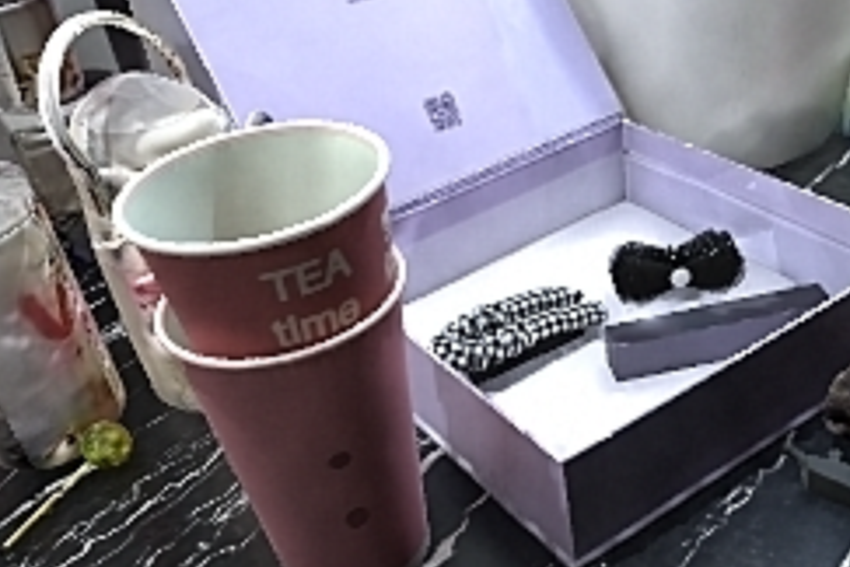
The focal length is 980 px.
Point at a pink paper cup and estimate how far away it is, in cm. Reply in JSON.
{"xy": [320, 509], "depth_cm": 36.7}
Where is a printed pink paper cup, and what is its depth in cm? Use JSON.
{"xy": [271, 264], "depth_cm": 29.7}
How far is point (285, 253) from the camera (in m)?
0.30
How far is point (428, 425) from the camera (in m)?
0.49
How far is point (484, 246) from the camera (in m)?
0.59
